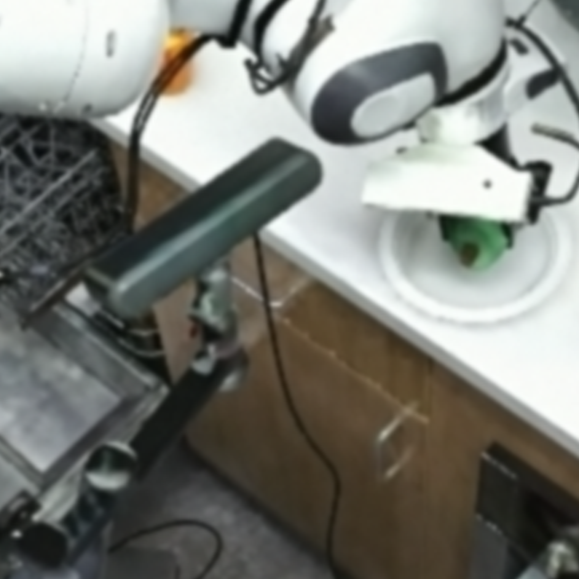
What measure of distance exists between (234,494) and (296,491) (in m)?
0.311

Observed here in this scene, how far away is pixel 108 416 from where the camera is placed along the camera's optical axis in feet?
6.777

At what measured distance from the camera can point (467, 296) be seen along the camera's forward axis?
4.340 ft

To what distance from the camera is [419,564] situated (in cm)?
176.0

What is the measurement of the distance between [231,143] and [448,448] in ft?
1.278

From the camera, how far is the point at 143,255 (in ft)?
2.959

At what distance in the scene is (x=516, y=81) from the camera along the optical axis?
3.776 ft

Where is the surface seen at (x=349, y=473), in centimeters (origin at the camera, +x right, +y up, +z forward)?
(7.4, -22.6, 172.2)

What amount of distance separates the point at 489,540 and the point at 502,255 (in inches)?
13.27

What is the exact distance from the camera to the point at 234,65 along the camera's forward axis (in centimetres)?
152.0

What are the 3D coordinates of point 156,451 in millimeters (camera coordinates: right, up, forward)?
(-93, -114, 981)

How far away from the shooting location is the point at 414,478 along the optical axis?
5.222ft

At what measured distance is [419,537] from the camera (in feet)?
5.577

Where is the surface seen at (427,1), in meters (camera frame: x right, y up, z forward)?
(0.099, 0.207, 1.047)

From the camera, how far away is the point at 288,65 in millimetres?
1060
